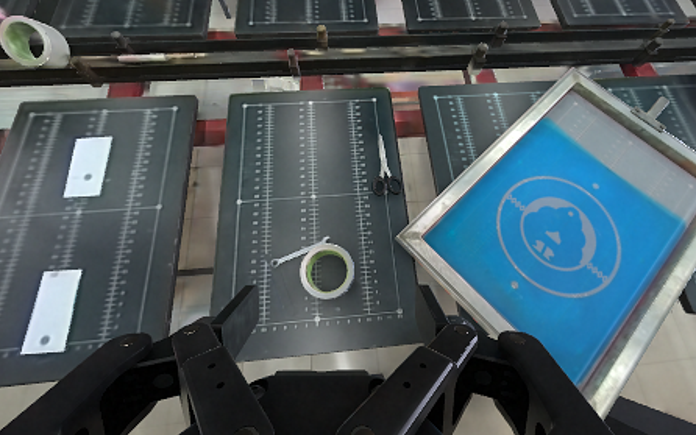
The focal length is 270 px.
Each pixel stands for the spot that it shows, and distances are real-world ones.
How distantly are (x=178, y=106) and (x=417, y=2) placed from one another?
0.73 meters

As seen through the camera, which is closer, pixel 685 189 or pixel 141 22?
pixel 685 189

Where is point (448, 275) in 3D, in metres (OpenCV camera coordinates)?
(0.197, 0.110, 0.510)

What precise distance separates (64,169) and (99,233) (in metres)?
0.18

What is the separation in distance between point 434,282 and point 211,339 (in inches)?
53.12

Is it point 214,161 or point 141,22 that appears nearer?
point 141,22

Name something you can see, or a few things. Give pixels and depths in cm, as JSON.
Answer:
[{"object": "tape roll", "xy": [308, 286], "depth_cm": 49.2}, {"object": "white rectangular card", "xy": [55, 311], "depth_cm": 53.8}]

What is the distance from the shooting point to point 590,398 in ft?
1.46

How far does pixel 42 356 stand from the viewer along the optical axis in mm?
519

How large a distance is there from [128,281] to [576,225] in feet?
3.06

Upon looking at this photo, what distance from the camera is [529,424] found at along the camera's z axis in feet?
0.25

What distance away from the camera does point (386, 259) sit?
0.55m

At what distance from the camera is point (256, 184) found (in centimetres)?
60.3

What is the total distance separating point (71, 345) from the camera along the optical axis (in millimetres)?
523

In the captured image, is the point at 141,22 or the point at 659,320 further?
the point at 141,22

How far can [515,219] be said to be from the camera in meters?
0.56

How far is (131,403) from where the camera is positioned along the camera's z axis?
0.10 m

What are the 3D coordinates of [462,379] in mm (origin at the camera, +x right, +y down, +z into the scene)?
(42, 59, 97)
